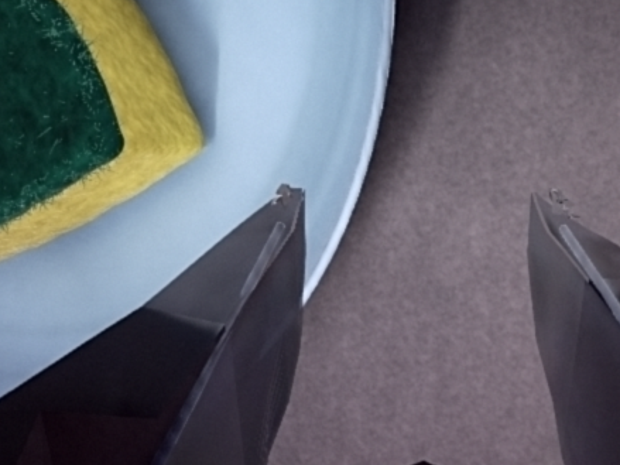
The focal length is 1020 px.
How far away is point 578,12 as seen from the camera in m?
0.167

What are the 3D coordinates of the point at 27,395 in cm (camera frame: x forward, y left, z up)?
(9.1, 2.4, -1.4)

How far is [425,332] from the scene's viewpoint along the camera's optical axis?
0.195 meters

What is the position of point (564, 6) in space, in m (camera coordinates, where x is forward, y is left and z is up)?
(0.167, -0.043, 0.038)

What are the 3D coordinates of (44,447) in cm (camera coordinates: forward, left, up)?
(6.7, 1.6, -1.3)

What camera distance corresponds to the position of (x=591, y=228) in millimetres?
176

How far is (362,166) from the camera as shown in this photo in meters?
0.162

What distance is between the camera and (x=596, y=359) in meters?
0.107

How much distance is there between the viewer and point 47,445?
6.8 centimetres

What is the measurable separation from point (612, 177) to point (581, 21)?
0.027 meters

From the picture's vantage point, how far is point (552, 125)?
174 millimetres

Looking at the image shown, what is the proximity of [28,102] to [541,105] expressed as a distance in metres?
0.088

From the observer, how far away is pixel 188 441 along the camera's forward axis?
0.308 feet

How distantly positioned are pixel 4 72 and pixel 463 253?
8.7 cm

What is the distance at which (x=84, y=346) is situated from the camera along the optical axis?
99 mm
